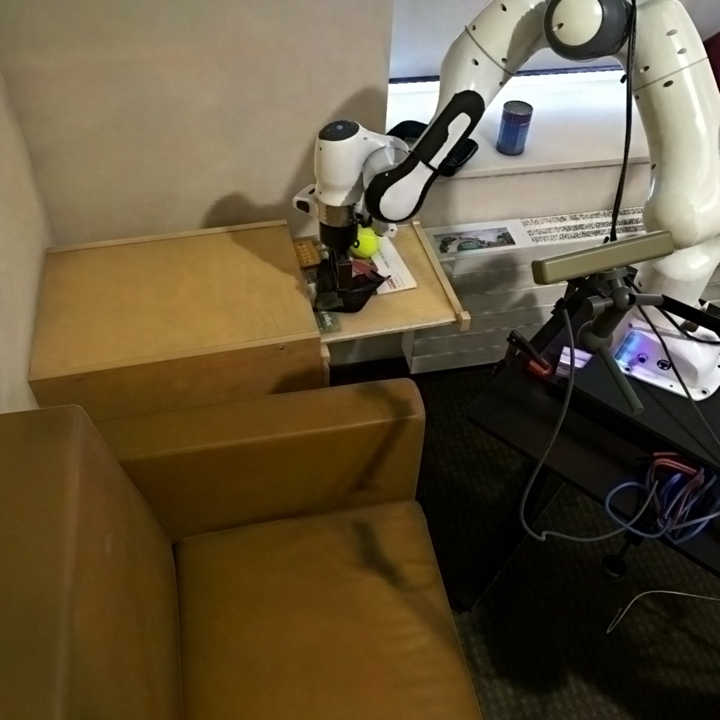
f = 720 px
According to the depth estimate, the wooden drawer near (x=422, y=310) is 1.55m from the camera.
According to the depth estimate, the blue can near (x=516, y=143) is 1.80m from the camera.
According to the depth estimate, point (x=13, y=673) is 0.85m from the camera.
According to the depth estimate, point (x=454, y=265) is 1.83m from the camera.
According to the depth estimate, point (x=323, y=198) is 1.29m from the camera.
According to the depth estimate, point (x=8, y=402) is 1.21m from the camera.
